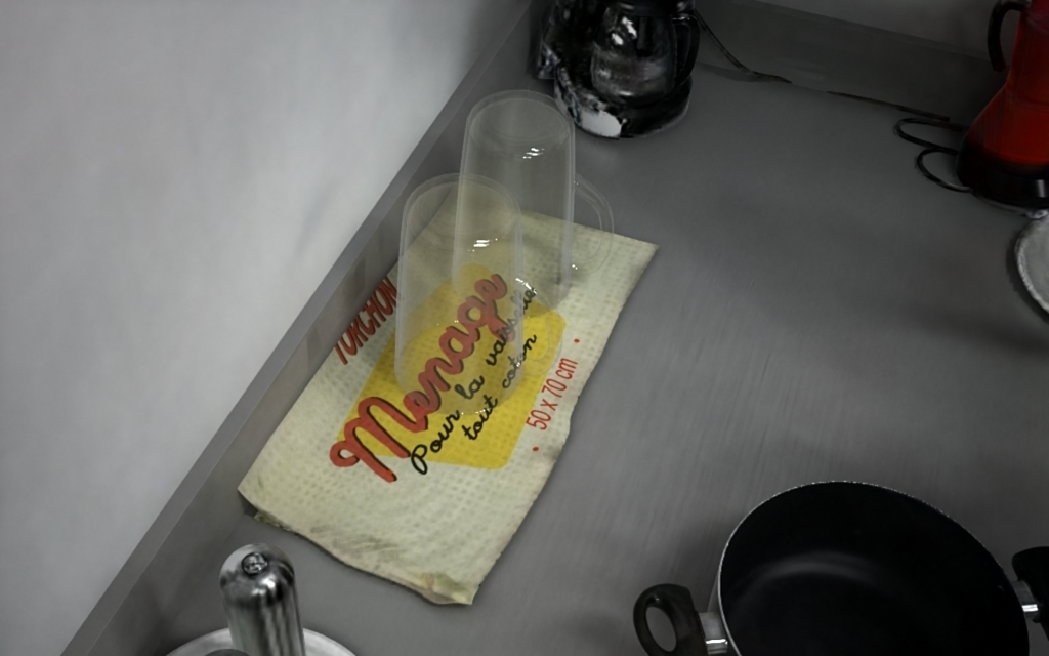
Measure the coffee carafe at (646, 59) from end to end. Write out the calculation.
Real size ≈ 12.9 cm
Opposite edges: (591, 56), (695, 63)
Size in the image = √((695 − 591)² + (63 − 56)²) = 104 px
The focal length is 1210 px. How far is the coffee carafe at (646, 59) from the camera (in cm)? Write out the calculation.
Distance = focal length × real size ÷ size in the image = 1210 × 12.9 ÷ 104 = 150.1 cm
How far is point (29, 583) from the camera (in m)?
0.82
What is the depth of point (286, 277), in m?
1.09
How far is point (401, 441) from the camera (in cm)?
117.1
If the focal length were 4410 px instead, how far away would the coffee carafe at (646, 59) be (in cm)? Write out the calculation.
Distance = focal length × real size ÷ size in the image = 4410 × 12.9 ÷ 104 = 547.0 cm
